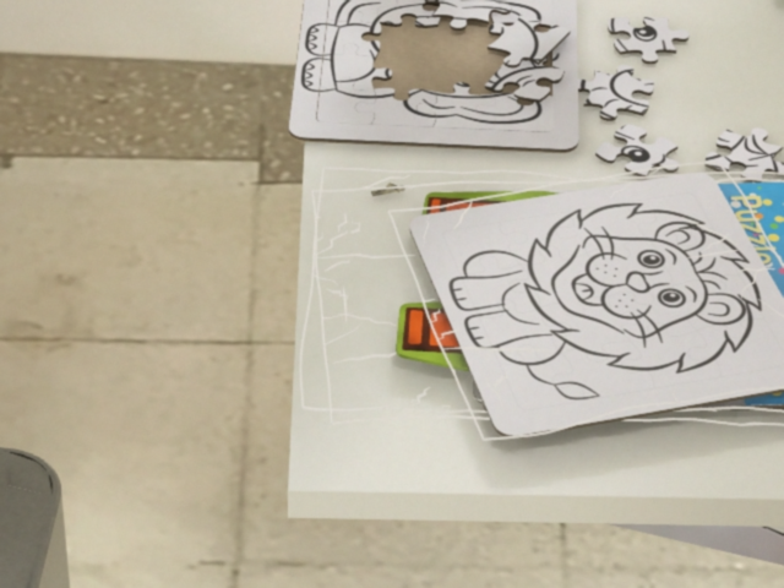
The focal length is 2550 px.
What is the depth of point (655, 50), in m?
1.191
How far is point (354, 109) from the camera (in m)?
1.150
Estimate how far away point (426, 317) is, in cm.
102.8
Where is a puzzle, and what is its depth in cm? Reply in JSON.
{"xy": [544, 347], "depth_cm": 100.8}
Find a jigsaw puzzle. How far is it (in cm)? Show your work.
Position in the image: (330, 105)
Edges: (318, 98), (374, 102)
Apparent span = √((374 − 318)² + (102 − 98)²) = 56 px
Physical span ≈ 2.5 cm
Distance from the camera = focal length × physical span / apparent span = 2550 × 2.5 / 56 = 113.8 cm
